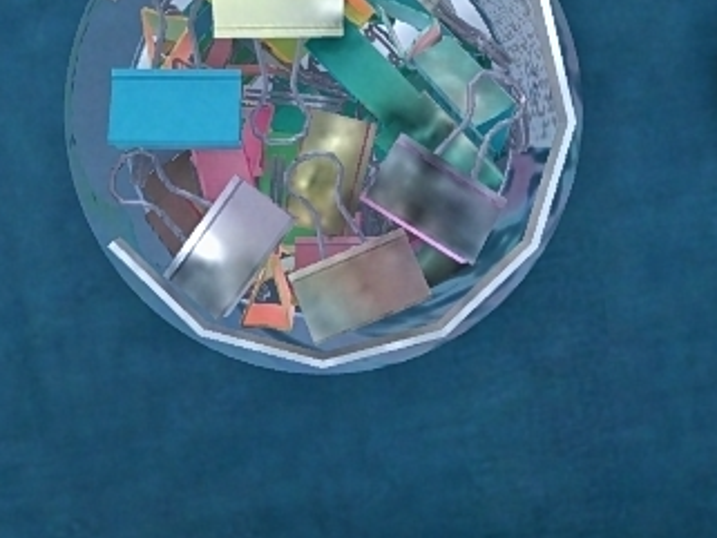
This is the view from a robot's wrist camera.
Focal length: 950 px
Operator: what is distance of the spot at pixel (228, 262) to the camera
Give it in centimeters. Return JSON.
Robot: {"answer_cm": 18.7}
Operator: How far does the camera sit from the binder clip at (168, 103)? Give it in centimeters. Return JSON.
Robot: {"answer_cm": 18.3}
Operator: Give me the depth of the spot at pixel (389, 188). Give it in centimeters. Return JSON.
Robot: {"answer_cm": 18.6}
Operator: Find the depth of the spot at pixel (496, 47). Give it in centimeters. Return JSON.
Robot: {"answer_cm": 20.1}
